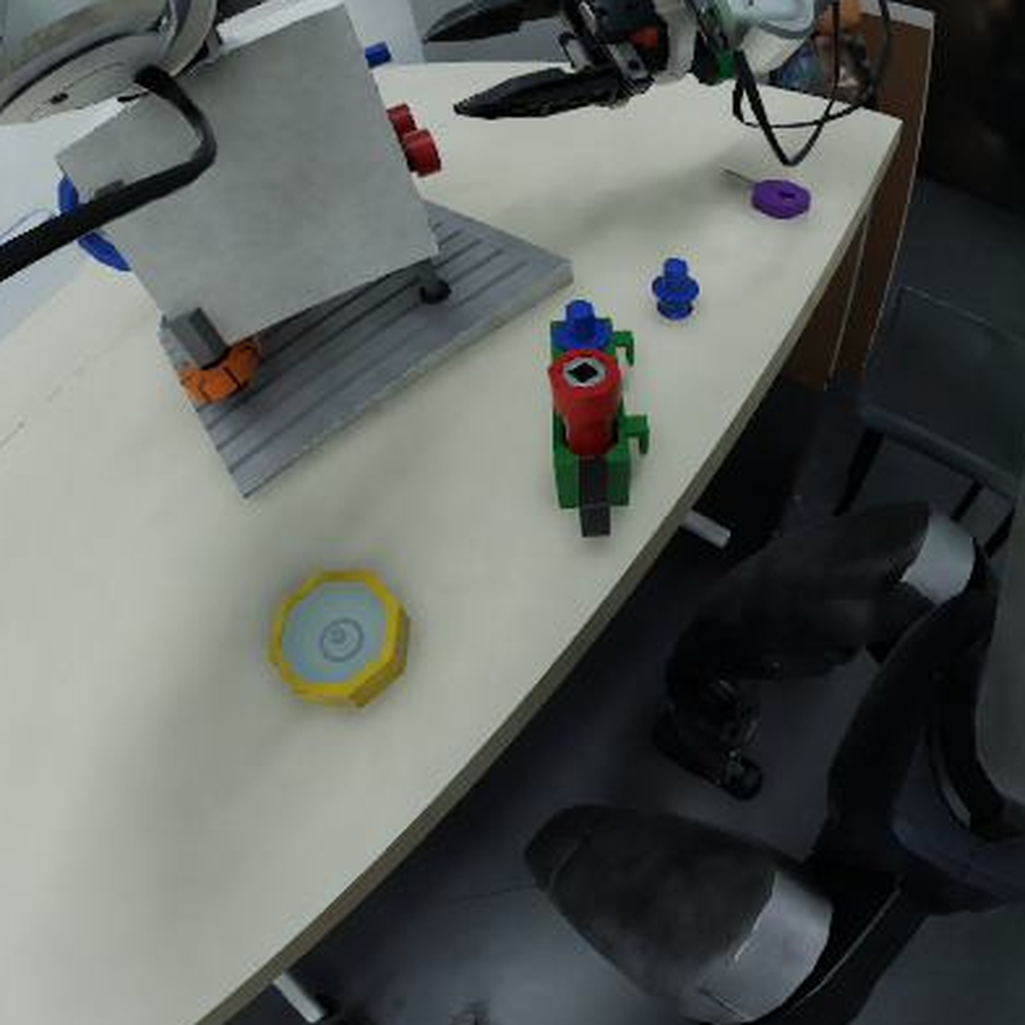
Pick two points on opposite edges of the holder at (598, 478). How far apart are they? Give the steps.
True span ≈ 2.7 cm
Opposite edges: (552, 468), (630, 468)
Apparent span = 630 - 552 = 78 px
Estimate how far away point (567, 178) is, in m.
0.382
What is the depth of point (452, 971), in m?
0.687
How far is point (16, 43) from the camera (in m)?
0.056
